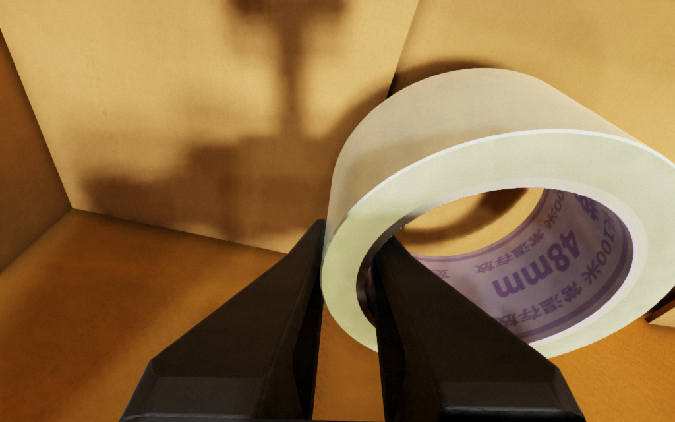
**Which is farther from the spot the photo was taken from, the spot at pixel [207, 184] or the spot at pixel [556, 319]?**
The spot at pixel [207, 184].

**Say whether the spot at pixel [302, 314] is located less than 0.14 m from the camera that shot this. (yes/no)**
Yes.

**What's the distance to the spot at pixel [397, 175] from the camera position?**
0.073 m.

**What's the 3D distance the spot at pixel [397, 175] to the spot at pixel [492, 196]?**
0.114 m.

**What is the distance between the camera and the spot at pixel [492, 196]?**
0.164 m.

